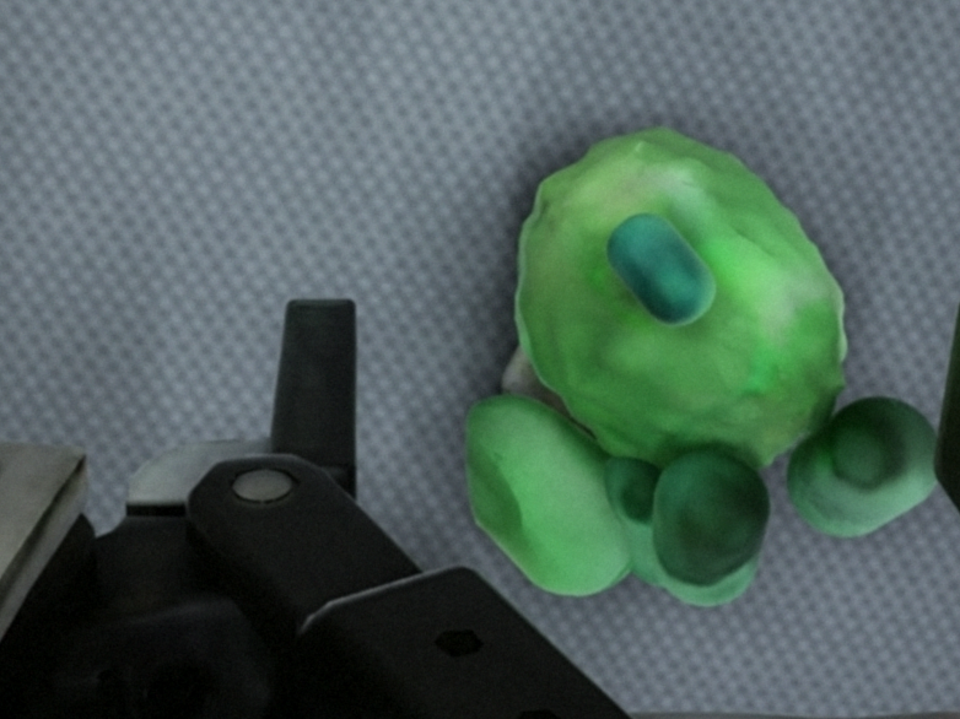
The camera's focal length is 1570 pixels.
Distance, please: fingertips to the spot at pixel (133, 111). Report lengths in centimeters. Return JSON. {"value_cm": 7.3}
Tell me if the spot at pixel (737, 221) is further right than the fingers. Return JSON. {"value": true}
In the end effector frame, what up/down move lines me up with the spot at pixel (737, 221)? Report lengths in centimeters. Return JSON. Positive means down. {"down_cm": -1.1}
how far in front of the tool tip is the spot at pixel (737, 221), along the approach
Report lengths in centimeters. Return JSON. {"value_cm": 1.1}
